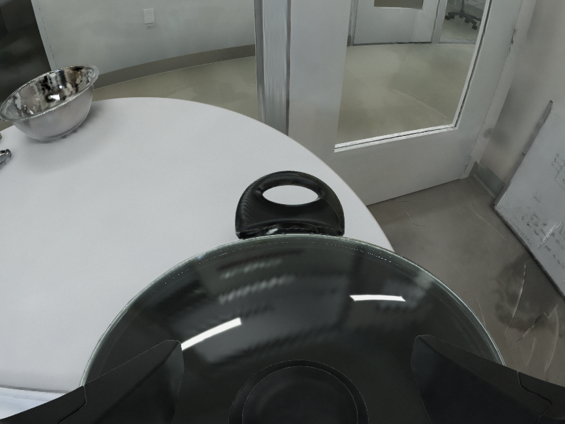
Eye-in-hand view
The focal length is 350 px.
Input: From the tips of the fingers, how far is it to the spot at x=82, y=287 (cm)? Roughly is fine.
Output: 32 centimeters
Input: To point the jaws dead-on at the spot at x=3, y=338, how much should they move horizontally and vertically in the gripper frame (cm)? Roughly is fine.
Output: 29 centimeters to the left, 13 centimeters down
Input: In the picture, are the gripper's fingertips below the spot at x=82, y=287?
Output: Yes
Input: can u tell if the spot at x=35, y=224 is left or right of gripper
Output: Left
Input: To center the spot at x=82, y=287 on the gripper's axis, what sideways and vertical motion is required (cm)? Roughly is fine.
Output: 21 centimeters to the left, 8 centimeters down
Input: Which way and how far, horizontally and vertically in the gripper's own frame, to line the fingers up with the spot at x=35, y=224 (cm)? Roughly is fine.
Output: 32 centimeters to the left, 3 centimeters down
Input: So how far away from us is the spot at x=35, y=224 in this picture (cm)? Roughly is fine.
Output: 38 centimeters
